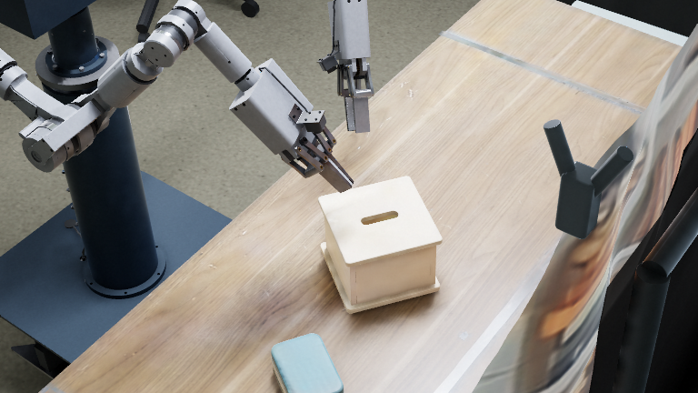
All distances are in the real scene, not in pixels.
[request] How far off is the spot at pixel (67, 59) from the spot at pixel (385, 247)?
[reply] 87 cm
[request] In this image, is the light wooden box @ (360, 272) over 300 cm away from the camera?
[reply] no
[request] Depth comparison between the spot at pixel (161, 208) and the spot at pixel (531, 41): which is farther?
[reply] the spot at pixel (161, 208)
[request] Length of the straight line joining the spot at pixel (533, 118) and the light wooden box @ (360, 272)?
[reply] 54 cm
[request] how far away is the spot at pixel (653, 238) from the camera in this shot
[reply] 83 cm
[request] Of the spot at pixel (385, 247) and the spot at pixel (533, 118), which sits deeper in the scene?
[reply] the spot at pixel (533, 118)
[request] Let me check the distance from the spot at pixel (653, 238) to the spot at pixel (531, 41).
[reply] 150 cm
